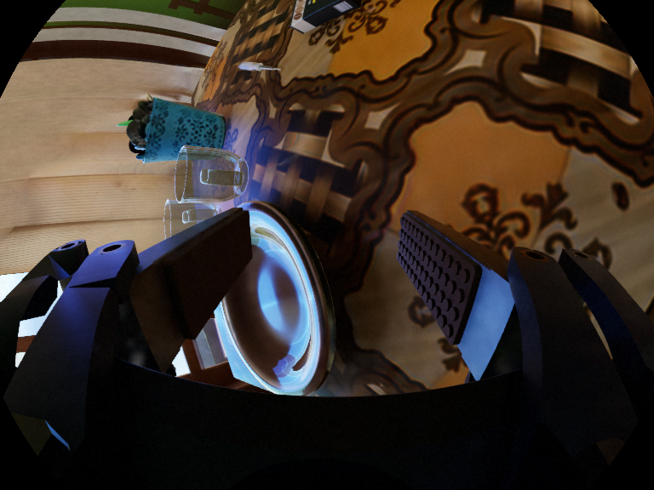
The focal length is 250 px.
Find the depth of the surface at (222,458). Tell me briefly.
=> Maybe 1.1 cm.
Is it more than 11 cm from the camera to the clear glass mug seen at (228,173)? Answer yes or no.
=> yes
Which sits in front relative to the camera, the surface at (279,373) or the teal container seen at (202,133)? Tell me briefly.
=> The surface at (279,373) sits closer.
